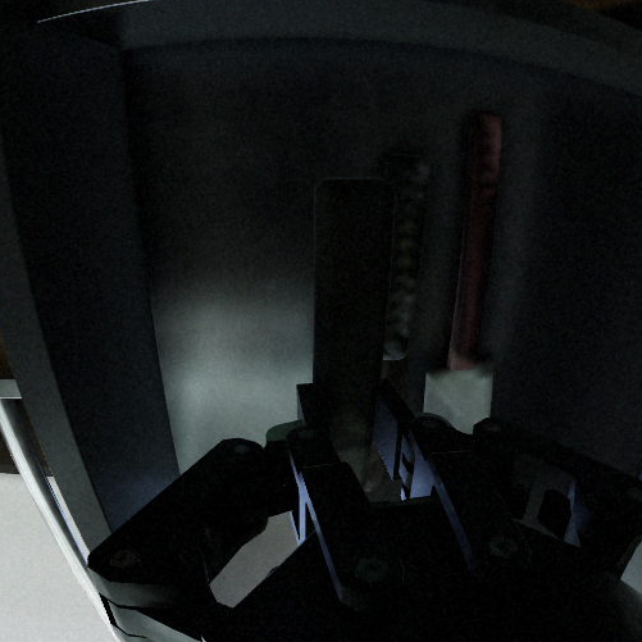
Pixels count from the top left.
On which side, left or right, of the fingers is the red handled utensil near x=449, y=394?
Right.

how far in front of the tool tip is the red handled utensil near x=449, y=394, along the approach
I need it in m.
0.112 m.

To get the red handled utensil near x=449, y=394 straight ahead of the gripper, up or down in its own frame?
Down.

